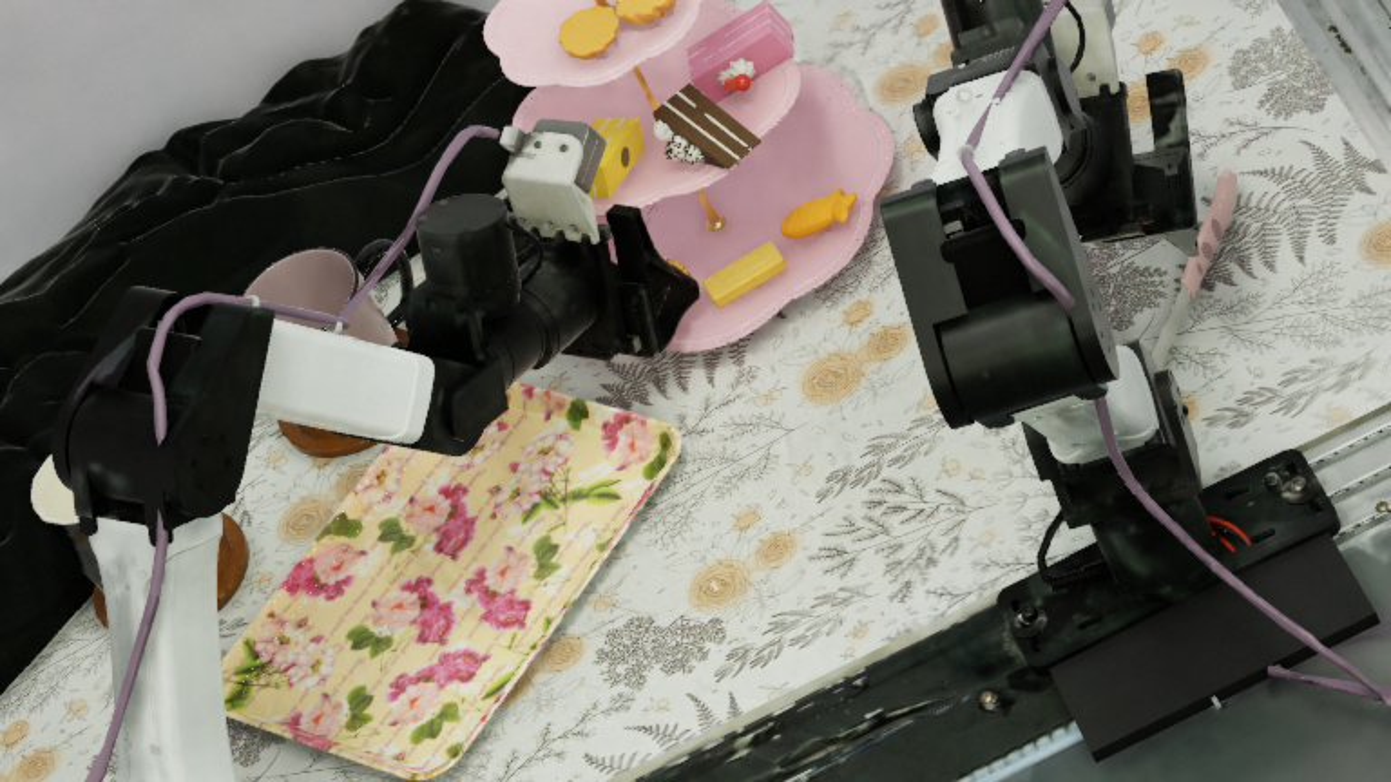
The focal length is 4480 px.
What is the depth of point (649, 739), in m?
2.709
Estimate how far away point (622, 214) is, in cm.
281.3
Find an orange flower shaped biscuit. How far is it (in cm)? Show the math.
Location: (596, 38)
Edge pixels: (561, 46), (618, 18)
Apparent span = √((618 − 561)² + (46 − 18)²) = 64 px
Actual span ≈ 4.0 cm
Depth = focal length × actual span ÷ apparent span = 4480 × 4.0 ÷ 64 = 280.0 cm
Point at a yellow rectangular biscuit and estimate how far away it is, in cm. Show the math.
Location: (745, 268)
Edge pixels: (710, 295), (780, 253)
Apparent span = √((780 − 710)² + (295 − 253)²) = 82 px
Actual span ≈ 5.3 cm
Depth = focal length × actual span ÷ apparent span = 4480 × 5.3 ÷ 82 = 289.6 cm
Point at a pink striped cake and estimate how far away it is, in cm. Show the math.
Location: (727, 49)
Edge pixels: (723, 25), (756, 78)
Apparent span = √((756 − 723)² + (78 − 25)²) = 62 px
Actual span ≈ 4.2 cm
Depth = focal length × actual span ÷ apparent span = 4480 × 4.2 ÷ 62 = 303.5 cm
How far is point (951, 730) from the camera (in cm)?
261.8
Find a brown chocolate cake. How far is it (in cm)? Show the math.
Location: (714, 136)
Edge pixels: (679, 161), (721, 108)
Apparent span = √((721 − 679)² + (161 − 108)²) = 68 px
Actual span ≈ 4.3 cm
Depth = focal length × actual span ÷ apparent span = 4480 × 4.3 ÷ 68 = 283.3 cm
